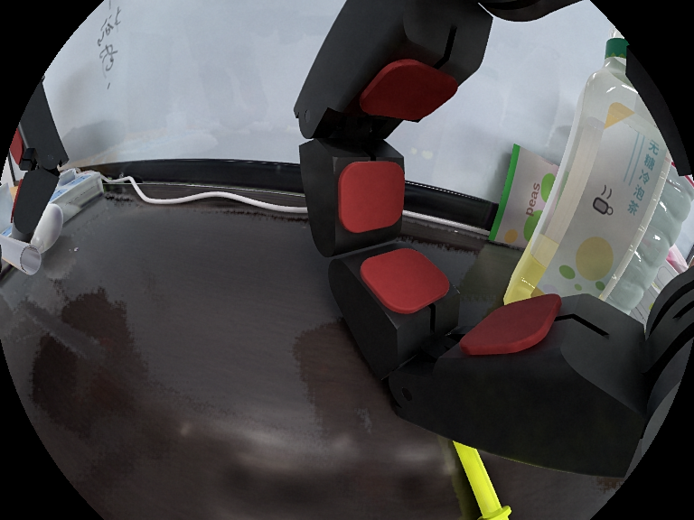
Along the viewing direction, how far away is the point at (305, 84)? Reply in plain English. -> Somewhere near 8.7 cm.
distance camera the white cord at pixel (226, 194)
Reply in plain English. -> Roughly 22.1 cm.
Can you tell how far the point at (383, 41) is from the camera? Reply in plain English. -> Roughly 4.7 cm.
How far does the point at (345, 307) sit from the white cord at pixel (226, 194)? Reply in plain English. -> Approximately 18.7 cm.
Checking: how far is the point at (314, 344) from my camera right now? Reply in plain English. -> The depth is 11.6 cm.
